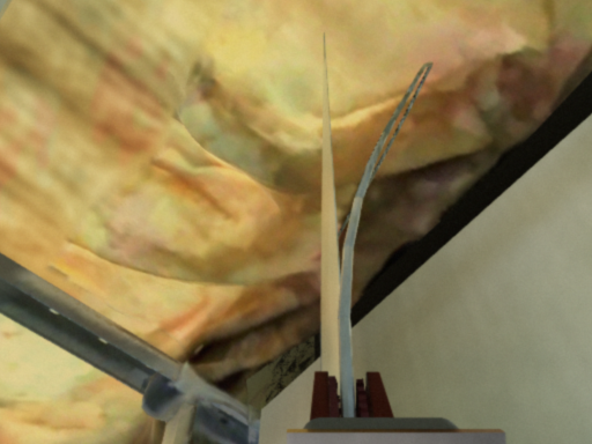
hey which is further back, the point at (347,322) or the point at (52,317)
The point at (52,317) lies farther out.
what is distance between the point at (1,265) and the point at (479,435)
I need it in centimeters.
roughly 60.7 centimetres
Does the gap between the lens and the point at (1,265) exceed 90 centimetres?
no
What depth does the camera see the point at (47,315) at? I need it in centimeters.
Roughly 63.4 centimetres from the viewpoint.
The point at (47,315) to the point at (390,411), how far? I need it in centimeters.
I'd say 56.7 centimetres.
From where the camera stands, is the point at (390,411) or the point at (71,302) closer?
The point at (390,411), by the look of it.
